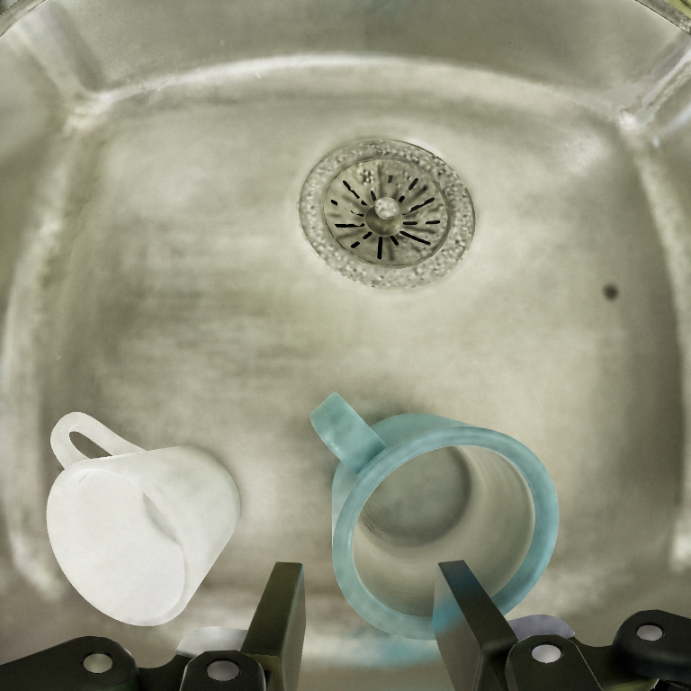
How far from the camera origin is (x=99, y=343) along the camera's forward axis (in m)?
0.197

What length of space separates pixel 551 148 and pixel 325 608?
14.35 inches

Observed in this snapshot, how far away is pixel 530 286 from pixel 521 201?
64 mm

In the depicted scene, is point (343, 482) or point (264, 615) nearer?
point (264, 615)

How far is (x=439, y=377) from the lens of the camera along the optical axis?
0.654 feet

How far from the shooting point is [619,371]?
20.0 centimetres

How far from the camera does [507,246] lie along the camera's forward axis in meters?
0.214

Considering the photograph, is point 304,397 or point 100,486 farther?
point 304,397

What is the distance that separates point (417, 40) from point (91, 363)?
318 mm

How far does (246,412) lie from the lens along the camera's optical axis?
0.637 feet

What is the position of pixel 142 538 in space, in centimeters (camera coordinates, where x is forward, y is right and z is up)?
(15.8, -11.3, -10.8)

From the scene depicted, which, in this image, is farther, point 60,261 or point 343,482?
point 60,261

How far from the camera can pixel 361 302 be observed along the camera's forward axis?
20.7cm

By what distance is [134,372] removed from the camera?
0.195 meters

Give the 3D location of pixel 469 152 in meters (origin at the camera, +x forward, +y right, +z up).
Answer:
(0.224, 0.089, 0.140)

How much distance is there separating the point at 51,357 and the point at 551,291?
345mm

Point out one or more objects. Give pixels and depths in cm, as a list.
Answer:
- white mug (163, 528): 17.6 cm
- teal mug (498, 498): 14.4 cm

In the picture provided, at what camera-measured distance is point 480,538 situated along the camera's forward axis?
14.6 cm
